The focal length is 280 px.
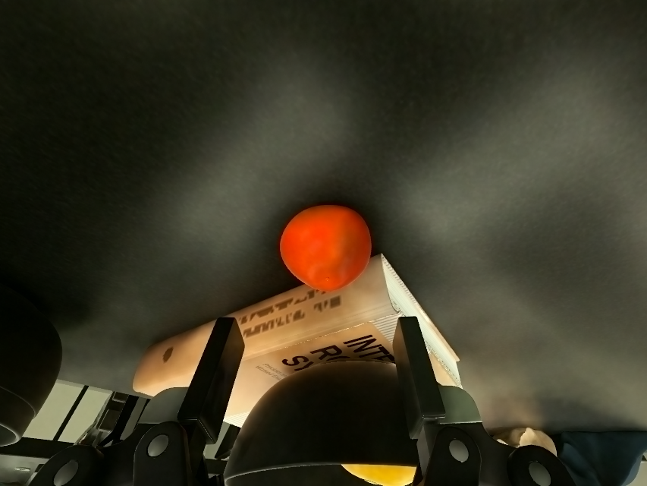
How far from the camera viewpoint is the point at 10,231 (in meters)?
0.186

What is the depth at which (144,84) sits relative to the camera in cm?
12.2

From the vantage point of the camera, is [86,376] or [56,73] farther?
[86,376]

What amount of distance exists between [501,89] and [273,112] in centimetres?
9.8

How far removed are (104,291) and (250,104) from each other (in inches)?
7.69

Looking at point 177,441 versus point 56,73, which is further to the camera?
point 56,73

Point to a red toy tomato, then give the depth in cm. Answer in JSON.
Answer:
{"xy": [316, 260], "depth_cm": 13.3}

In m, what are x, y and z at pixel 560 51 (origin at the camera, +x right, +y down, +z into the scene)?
(0.092, -0.074, 0.104)

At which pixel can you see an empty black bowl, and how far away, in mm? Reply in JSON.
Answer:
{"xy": [21, 364], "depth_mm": 196}

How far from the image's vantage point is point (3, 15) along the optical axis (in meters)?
0.109

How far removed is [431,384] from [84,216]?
7.99 inches

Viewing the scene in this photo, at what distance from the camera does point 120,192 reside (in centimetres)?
16.1

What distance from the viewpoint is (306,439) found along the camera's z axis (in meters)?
0.135

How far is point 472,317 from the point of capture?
0.763 ft

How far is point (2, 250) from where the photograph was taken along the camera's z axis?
0.198 meters

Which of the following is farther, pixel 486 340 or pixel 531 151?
pixel 486 340

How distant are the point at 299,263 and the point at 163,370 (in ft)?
0.613

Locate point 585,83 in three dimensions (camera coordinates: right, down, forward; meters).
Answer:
(0.109, -0.066, 0.111)

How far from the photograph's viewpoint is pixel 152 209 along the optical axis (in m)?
0.168
